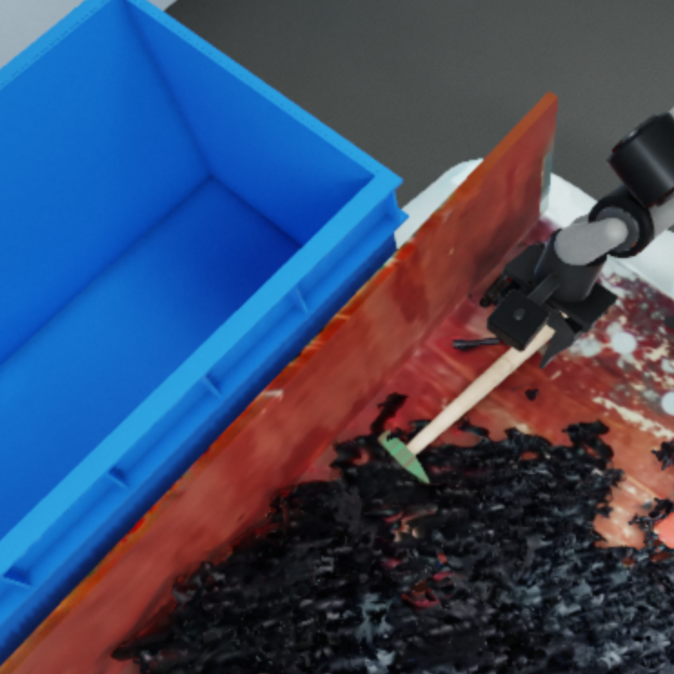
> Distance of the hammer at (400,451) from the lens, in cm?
95.0cm.
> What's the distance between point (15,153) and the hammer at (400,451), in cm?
52.7cm.
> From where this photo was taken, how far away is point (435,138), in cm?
204.2cm.
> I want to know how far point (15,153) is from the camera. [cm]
96.7cm.
